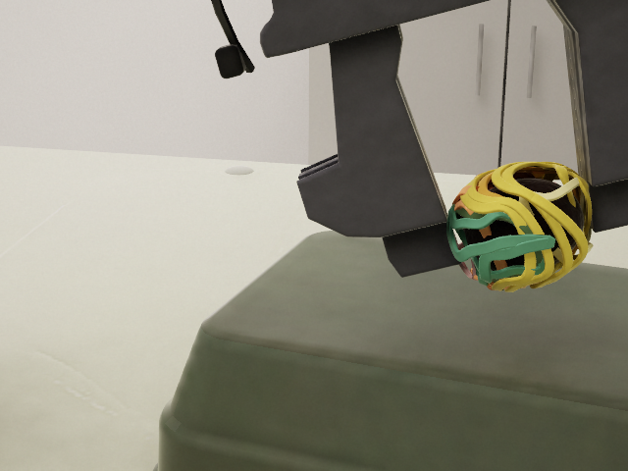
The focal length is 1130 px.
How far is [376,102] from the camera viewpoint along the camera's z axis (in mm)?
254

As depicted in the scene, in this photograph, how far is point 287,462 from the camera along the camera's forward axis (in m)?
0.269

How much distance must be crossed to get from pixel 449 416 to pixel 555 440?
0.078 feet

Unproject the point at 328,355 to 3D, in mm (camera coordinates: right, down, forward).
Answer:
(3, 28, 265)

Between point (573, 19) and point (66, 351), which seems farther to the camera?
point (66, 351)

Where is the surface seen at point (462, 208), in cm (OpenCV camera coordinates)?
(3.4, -0.6, 26.4)

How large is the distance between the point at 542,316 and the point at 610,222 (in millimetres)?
35

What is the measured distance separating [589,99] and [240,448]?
11.5 cm

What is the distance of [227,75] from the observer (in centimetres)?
25.3

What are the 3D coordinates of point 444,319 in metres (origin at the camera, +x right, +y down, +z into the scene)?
(0.033, 0.021, 0.285)

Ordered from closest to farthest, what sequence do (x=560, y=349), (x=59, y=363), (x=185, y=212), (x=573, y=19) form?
(x=573, y=19) → (x=560, y=349) → (x=59, y=363) → (x=185, y=212)

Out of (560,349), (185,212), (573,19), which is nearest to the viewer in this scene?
(573,19)

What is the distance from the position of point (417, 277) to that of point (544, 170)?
5.4 centimetres

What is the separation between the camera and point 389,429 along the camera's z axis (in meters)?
0.261

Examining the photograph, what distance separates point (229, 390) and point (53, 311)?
16.3 cm

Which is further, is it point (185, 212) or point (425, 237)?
point (185, 212)

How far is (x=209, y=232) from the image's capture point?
1.652 ft

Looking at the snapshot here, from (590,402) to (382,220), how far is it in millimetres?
61

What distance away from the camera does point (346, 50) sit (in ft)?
0.826

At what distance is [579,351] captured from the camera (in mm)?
268

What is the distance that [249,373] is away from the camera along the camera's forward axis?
272mm

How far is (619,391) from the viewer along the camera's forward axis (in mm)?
249

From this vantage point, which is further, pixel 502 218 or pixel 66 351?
pixel 66 351
